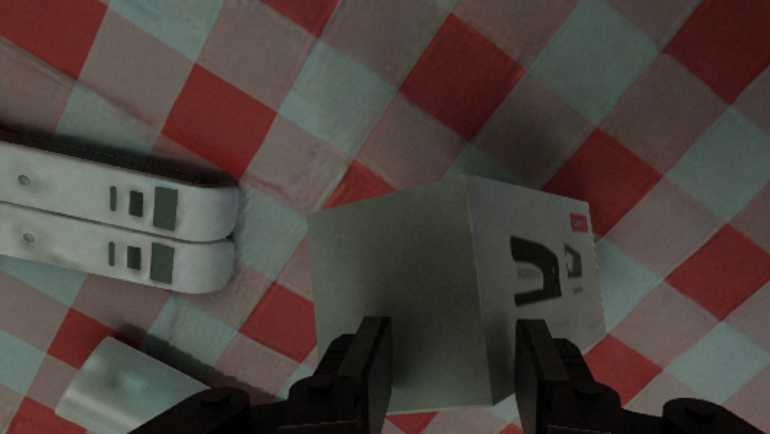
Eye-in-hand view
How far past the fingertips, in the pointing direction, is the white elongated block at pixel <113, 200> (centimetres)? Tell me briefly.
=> 11.8 centimeters along the approach axis.
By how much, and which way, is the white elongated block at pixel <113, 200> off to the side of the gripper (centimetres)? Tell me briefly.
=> Probably 15.5 centimeters to the left.
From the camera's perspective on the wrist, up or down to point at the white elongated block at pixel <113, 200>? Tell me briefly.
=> It's up.
